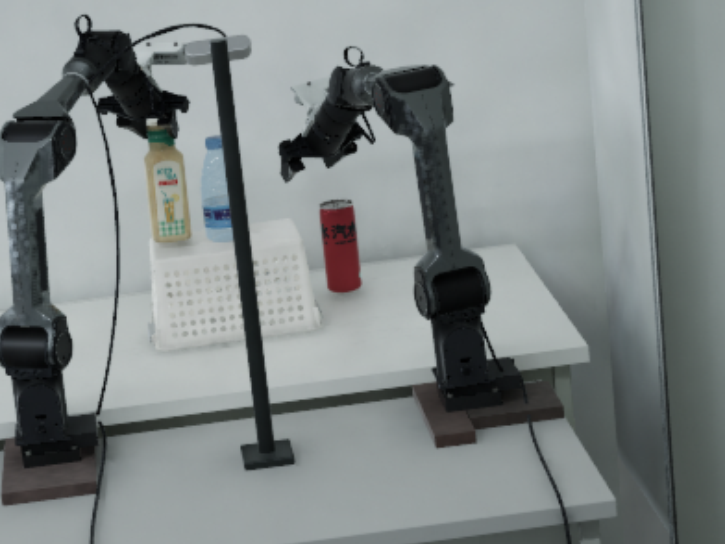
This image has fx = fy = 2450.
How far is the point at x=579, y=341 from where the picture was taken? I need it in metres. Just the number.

3.62

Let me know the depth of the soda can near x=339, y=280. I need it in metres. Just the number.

3.97

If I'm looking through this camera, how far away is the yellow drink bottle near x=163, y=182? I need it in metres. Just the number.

3.77

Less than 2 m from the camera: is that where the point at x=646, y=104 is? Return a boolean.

False

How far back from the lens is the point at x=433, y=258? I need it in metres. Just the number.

3.42

